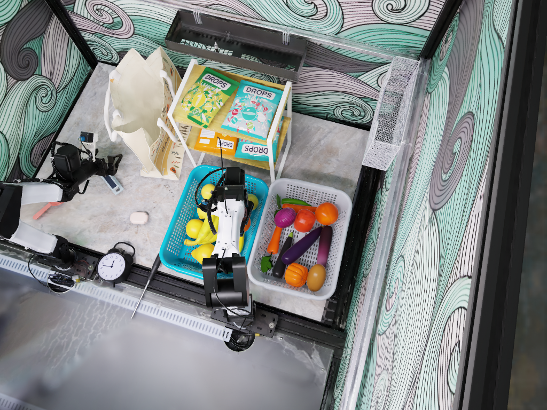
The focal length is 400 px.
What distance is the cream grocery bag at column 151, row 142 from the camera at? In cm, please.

126 cm

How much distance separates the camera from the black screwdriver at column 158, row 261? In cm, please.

131 cm

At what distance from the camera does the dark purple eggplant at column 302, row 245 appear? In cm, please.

127 cm

